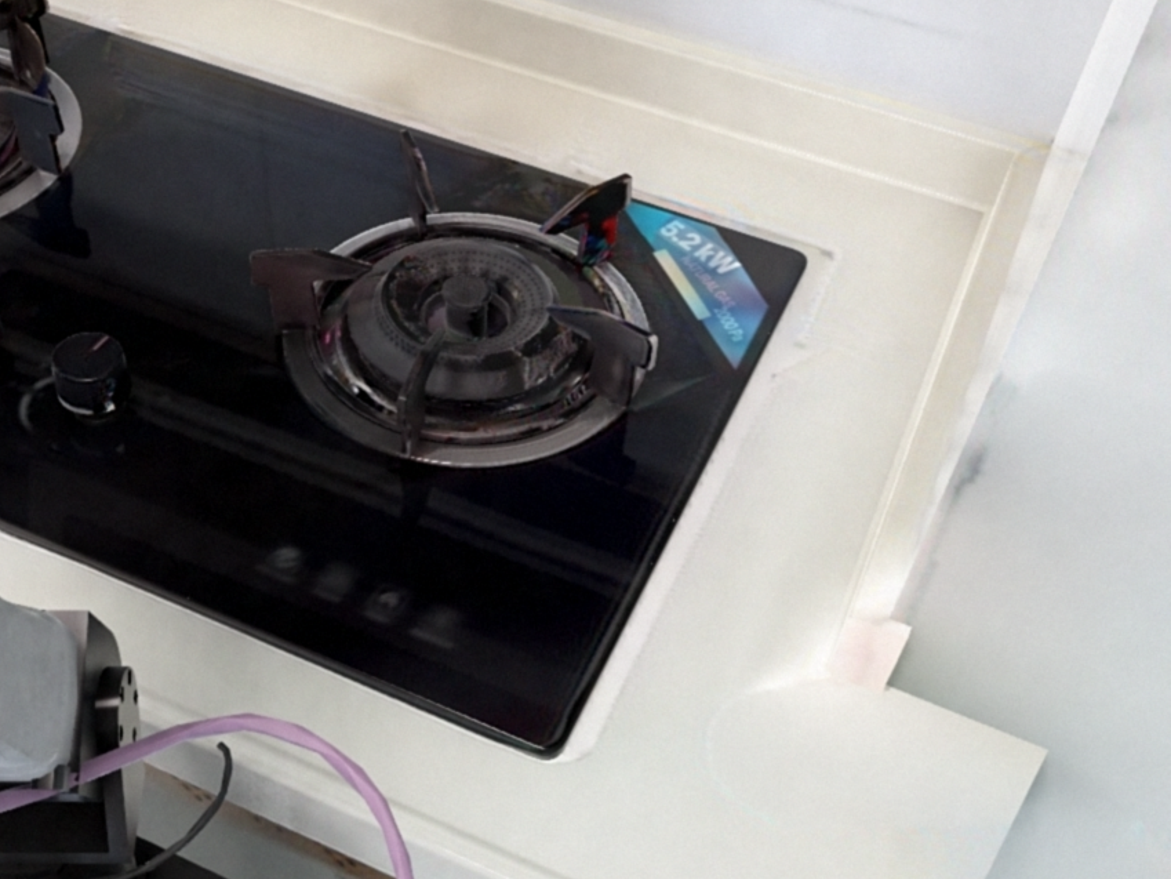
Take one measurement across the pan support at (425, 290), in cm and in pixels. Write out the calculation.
Physical size: about 21.4 cm
Edges: (273, 319), (613, 255)
Size in pixels = sqrt((613 - 273)^2 + (319 - 255)^2) = 346 px
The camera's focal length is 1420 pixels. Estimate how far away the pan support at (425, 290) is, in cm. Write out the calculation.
Depth = focal length * physical size / size in pixels = 1420 * 21.4 / 346 = 87.8 cm
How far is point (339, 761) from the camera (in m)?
0.49
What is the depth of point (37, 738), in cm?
44.5
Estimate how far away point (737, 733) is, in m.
0.69
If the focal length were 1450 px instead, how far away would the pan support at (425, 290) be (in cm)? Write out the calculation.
Depth = focal length * physical size / size in pixels = 1450 * 21.4 / 346 = 89.7 cm
